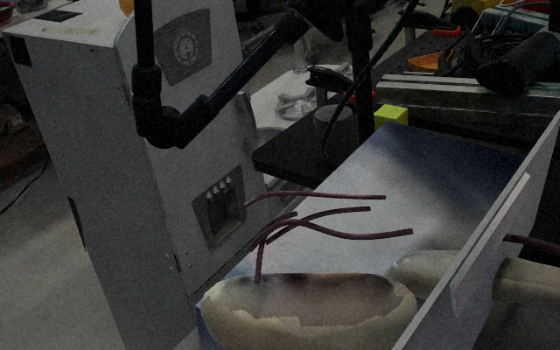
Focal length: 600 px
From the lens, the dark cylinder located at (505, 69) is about 660 millimetres away.
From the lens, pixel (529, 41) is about 710 millimetres away.
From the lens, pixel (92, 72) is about 904 millimetres away.
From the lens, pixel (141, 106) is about 521 millimetres away.
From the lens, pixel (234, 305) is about 261 millimetres away.
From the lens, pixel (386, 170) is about 410 millimetres away.
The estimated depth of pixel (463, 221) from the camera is 359 millimetres.
